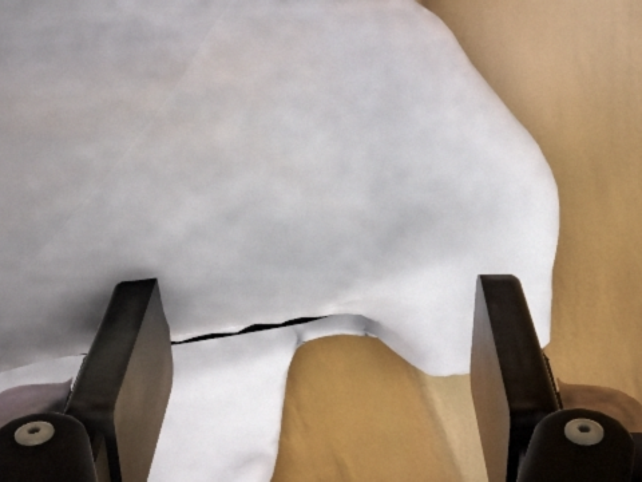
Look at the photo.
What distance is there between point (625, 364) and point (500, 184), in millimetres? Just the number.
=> 86
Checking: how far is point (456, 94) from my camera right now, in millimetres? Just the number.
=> 171
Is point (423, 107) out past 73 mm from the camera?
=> Yes
